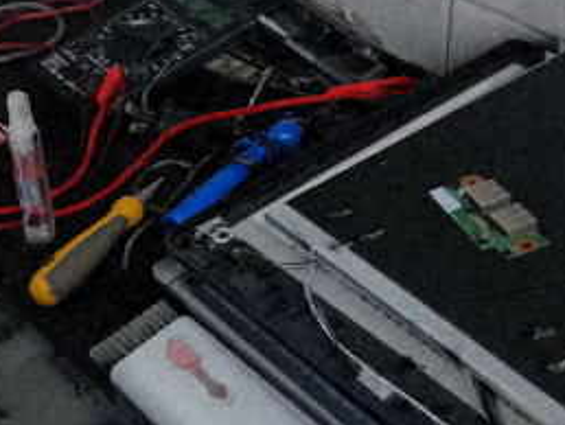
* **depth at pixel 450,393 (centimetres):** 46.2
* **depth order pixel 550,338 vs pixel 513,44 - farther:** pixel 513,44
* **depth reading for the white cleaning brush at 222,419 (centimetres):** 48.3
